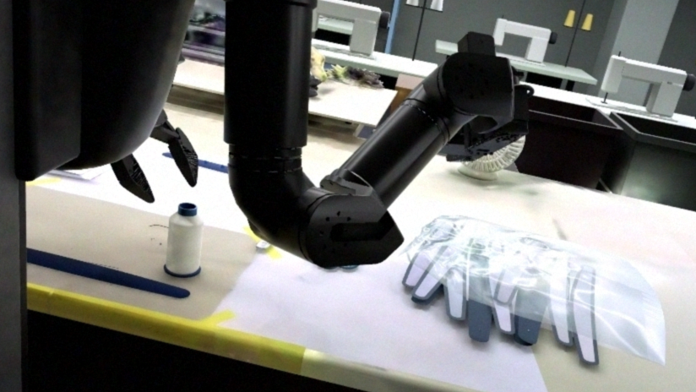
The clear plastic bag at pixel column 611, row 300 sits 116.1 cm from the camera.
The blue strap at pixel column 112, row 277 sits 100.4 cm from the camera.
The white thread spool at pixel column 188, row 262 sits 103.7 cm from the camera.
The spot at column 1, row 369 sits 60.8 cm from the camera.
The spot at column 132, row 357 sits 170.3 cm from the camera.
